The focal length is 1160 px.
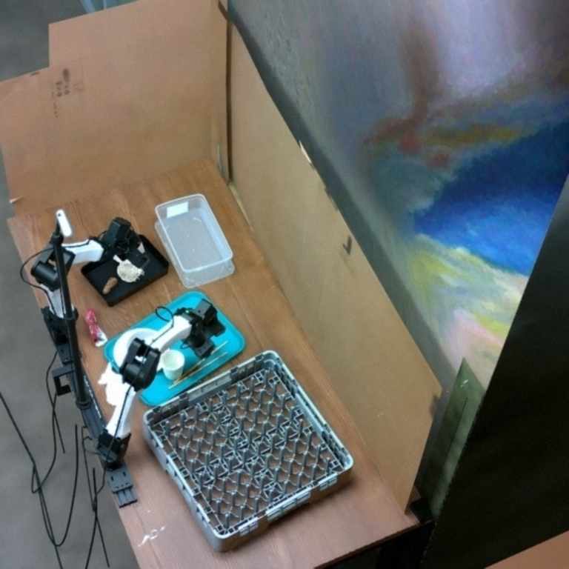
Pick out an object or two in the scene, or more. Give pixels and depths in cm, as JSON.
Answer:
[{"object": "red snack wrapper", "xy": [91, 319], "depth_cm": 391.1}, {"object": "grey dishwasher rack", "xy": [284, 507], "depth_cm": 352.3}, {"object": "clear plastic bin", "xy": [210, 258], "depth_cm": 411.5}, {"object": "clear lid", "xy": [230, 273], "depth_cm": 409.1}, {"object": "cream cup", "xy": [170, 369], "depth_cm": 375.1}]

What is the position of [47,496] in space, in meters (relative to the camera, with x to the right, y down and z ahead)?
(-0.894, 0.802, 4.378)

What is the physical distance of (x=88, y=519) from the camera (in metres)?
4.333

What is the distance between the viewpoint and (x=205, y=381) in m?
3.714

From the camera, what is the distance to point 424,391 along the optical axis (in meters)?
3.101

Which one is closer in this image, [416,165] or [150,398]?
[416,165]

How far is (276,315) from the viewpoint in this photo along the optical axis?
4001 mm

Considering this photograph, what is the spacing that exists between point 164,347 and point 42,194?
3.320ft

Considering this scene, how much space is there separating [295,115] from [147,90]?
0.644 metres

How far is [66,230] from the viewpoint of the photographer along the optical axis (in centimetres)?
301.2

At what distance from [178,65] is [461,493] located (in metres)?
1.698

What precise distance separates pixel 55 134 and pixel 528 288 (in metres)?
1.967

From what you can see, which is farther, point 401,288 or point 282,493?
point 282,493

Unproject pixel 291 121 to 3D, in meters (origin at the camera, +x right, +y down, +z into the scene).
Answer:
(0.022, -0.512, 3.650)

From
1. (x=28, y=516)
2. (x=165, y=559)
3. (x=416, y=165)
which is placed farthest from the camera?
(x=28, y=516)

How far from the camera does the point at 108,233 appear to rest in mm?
3785

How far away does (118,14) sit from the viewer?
3655 millimetres

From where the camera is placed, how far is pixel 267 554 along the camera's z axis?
3.499m
